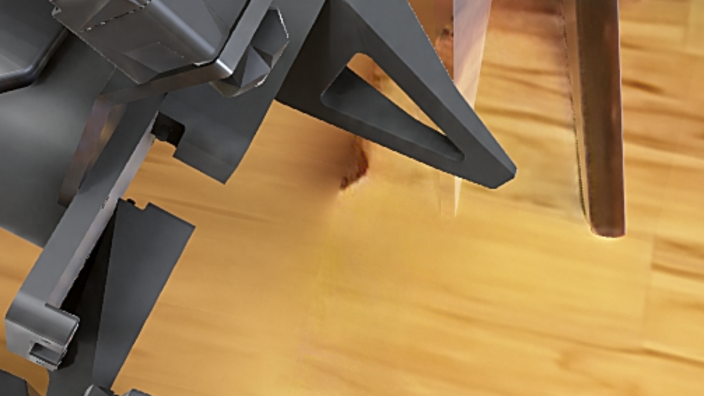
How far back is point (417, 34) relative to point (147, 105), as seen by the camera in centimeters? 3.8
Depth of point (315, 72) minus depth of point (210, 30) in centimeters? 12.2
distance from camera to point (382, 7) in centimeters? 23.1
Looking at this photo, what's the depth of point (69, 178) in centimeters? 18.4
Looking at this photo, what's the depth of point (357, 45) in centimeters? 23.7
